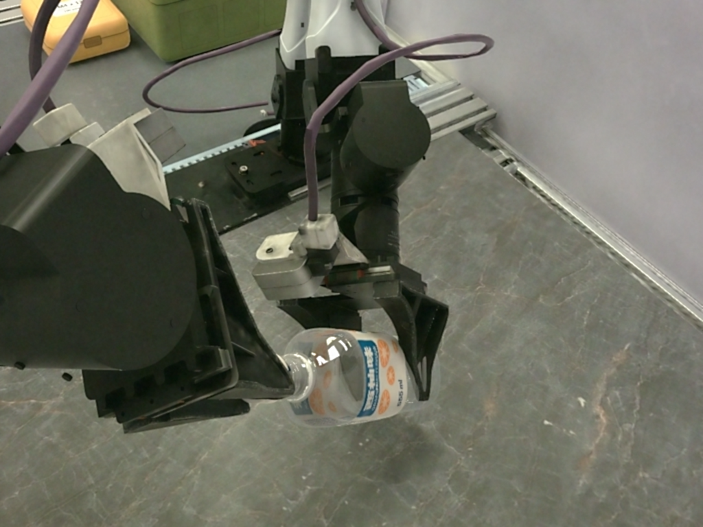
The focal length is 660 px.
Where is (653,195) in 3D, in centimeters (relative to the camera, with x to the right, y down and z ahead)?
(36.9, -8.3, 80.1)

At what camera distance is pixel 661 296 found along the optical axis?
806 millimetres

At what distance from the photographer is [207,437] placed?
594 mm

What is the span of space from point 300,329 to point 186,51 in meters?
0.49

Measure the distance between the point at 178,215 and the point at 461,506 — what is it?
392 millimetres

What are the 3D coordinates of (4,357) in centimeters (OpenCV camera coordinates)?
(-11.2, 3.1, 21.2)

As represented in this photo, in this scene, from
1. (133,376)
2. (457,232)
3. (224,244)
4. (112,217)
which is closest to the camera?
(112,217)

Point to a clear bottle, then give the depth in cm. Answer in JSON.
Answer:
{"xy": [371, 365], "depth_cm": 45.5}

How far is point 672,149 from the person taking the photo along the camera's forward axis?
2.479ft

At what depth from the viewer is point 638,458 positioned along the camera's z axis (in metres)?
0.62

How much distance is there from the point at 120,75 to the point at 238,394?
0.72m

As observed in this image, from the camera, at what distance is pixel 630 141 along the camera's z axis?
2.615 feet

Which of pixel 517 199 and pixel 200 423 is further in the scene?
pixel 517 199

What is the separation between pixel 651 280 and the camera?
0.80 metres

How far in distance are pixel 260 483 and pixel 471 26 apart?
2.270ft

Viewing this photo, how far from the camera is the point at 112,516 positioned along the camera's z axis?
1.780 feet

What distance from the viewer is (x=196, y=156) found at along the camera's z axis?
0.82 m

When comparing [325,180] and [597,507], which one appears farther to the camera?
[325,180]
